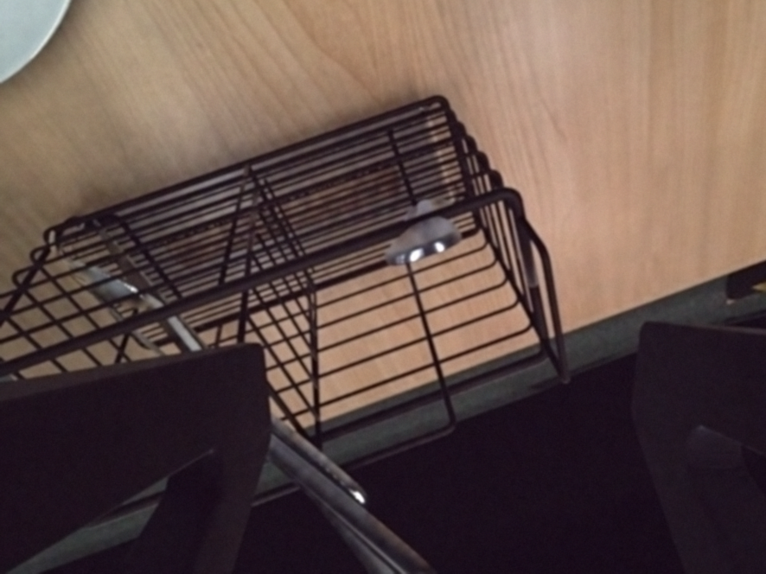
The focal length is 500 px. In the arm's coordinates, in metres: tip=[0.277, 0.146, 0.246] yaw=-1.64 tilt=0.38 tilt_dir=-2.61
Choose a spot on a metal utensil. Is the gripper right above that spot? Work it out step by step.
Metal utensil: at (420, 236)
Where the gripper would land: (345, 39)
Gap right in the picture ~ 0.004 m
Gap up in the picture ~ -0.005 m
Picture right, in the arm's axes = (cos(yaw), sin(yaw)) = (cos(-1.64), sin(-1.64)) = (-0.069, -0.998)
Picture up, in the arm's axes = (-sin(yaw), cos(yaw)) = (0.998, -0.069)
Move = gap right * picture right + gap up * picture up = 0.004 * (-0.069, -0.998) + (-0.005) * (0.998, -0.069) = (-0.005, -0.004) m
New position = tip + move = (0.277, 0.146) + (-0.005, -0.004) = (0.272, 0.142) m
Distance to move = sqrt((-0.005)**2 + (-0.004)**2) = 0.006 m
Lined up (within 0.02 m)? 0.006 < 0.02, so yes
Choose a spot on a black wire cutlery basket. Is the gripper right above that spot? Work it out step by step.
Black wire cutlery basket: at (371, 238)
Where the gripper would land: (345, 39)
Gap right in the picture ~ -0.004 m
Gap up in the picture ~ -0.032 m
Picture right, in the arm's axes = (cos(yaw), sin(yaw)) = (cos(-1.64), sin(-1.64)) = (-0.069, -0.998)
Picture up, in the arm's axes = (-sin(yaw), cos(yaw)) = (0.998, -0.069)
Move = gap right * picture right + gap up * picture up = -0.004 * (-0.069, -0.998) + (-0.032) * (0.998, -0.069) = (-0.032, 0.006) m
New position = tip + move = (0.277, 0.146) + (-0.032, 0.006) = (0.245, 0.152) m
Distance to move = sqrt((-0.032)**2 + 0.006**2) = 0.033 m
Lined up (within 0.02 m)? 0.033 >= 0.02, so no
